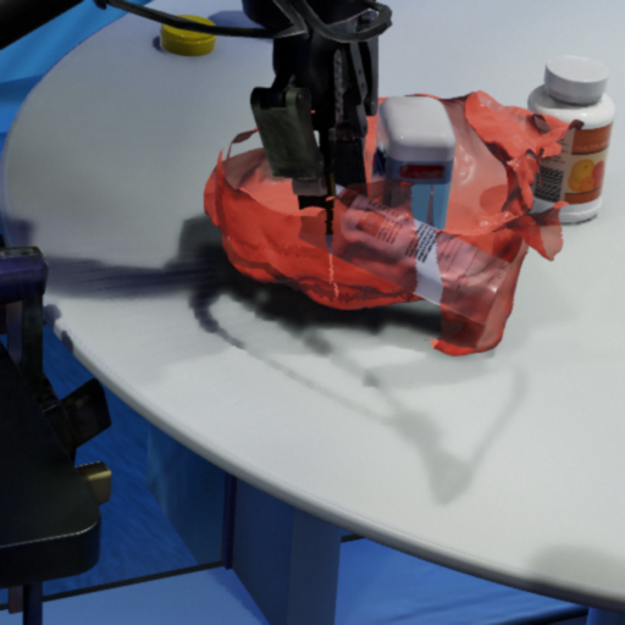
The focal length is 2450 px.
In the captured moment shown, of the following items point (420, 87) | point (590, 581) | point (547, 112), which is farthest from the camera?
point (420, 87)

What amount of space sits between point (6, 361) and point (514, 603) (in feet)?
5.554

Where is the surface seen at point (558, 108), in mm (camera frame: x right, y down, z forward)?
(152, -126, 1515)

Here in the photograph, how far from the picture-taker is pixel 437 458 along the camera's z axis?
1299 mm

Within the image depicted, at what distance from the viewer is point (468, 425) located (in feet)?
4.364

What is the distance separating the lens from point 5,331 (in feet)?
5.292

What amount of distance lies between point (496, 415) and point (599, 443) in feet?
0.193

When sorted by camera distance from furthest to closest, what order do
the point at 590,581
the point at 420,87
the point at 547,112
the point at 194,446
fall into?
the point at 420,87 > the point at 547,112 > the point at 194,446 > the point at 590,581

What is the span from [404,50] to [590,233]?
0.284 metres

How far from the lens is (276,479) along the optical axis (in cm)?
126.9

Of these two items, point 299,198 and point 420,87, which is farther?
point 420,87

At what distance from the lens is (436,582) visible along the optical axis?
2.998 meters

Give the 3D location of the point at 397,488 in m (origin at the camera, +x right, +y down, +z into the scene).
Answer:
(0.044, 0.091, 1.271)

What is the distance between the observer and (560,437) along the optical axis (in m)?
1.327

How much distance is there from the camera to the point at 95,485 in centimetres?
142.1

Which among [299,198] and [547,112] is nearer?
[299,198]

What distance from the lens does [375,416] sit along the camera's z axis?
4.362 ft

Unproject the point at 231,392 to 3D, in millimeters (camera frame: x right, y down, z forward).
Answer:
(-44, 44, 1338)

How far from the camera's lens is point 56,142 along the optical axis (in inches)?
62.41

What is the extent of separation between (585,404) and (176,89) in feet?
1.457

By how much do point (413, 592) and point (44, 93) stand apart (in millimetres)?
1448

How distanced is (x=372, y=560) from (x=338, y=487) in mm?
1778

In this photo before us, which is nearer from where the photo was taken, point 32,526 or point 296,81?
point 32,526
